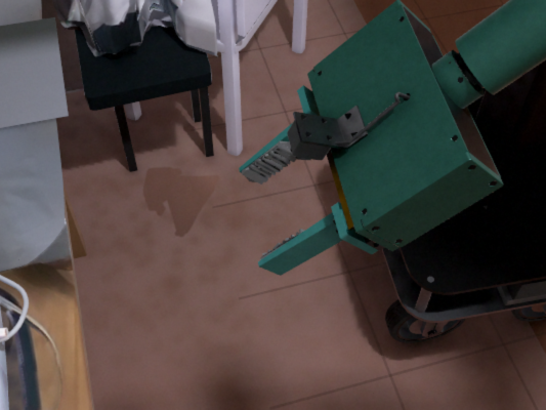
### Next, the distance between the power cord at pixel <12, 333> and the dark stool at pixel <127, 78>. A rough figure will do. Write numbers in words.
Eighty-nine centimetres

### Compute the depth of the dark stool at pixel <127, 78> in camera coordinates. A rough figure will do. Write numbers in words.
One hundred forty-nine centimetres

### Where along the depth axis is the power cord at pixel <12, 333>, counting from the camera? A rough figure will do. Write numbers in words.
Sixty-nine centimetres

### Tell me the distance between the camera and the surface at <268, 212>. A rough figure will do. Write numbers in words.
One hundred eighty-one centimetres

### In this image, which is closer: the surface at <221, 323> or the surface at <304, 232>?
The surface at <304, 232>

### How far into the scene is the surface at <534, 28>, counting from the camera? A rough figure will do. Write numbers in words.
Forty-three centimetres

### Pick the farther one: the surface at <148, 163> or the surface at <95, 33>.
The surface at <148, 163>

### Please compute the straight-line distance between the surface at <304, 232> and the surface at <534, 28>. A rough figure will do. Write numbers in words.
Twenty centimetres

